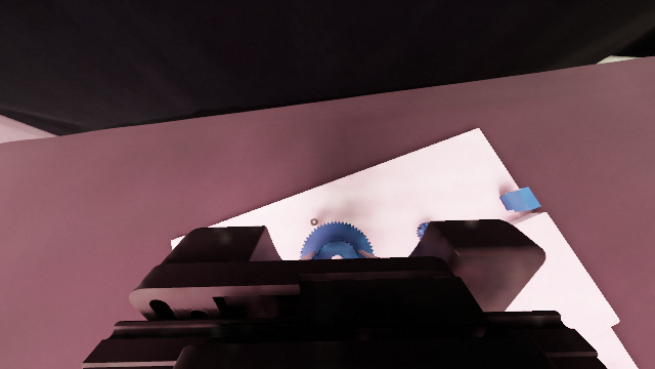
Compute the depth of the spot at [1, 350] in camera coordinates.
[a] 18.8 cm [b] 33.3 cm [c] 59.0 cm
a
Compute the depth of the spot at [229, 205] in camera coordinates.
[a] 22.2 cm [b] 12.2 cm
a
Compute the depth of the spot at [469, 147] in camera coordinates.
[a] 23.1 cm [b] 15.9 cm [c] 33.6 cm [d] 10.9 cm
a
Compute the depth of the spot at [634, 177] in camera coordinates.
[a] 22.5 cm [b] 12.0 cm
a
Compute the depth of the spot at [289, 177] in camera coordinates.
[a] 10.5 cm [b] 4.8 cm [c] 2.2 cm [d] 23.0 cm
d
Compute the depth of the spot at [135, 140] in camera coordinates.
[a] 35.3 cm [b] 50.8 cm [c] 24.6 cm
c
